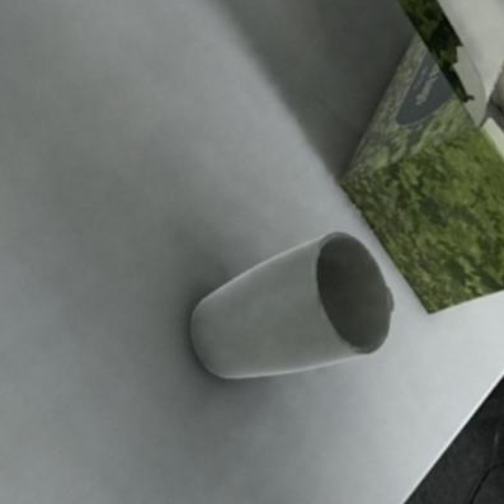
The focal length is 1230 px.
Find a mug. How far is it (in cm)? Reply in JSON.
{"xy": [272, 330], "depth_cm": 67.1}
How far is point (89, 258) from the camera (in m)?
0.670
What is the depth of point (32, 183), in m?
0.654
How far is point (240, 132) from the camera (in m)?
0.815
